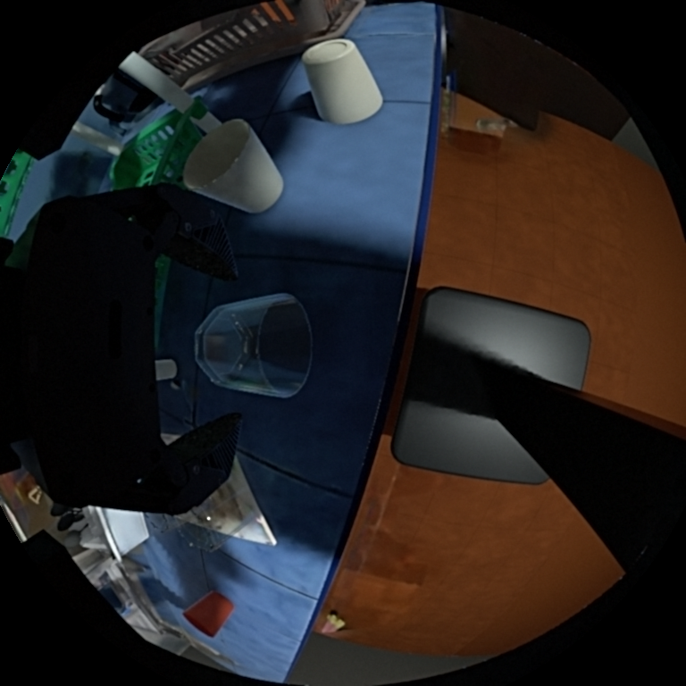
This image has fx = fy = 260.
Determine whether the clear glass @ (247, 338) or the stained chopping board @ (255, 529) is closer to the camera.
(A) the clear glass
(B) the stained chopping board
A
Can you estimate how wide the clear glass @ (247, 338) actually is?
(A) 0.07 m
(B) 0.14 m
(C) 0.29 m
A
